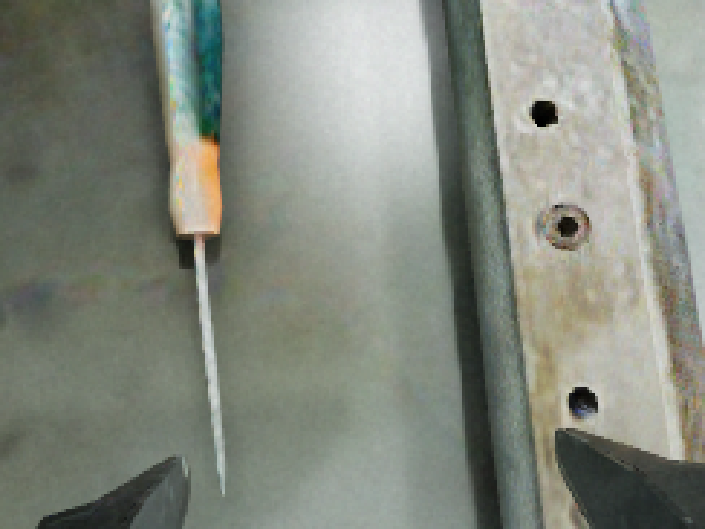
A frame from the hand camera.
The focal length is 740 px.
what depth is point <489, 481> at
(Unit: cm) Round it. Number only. 19
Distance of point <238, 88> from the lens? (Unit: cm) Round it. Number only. 21
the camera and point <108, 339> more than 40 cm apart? No.
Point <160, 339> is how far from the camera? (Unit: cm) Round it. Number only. 20
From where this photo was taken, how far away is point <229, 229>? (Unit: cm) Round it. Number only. 20
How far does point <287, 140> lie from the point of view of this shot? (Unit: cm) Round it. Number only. 21
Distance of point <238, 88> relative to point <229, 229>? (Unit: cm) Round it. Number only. 4
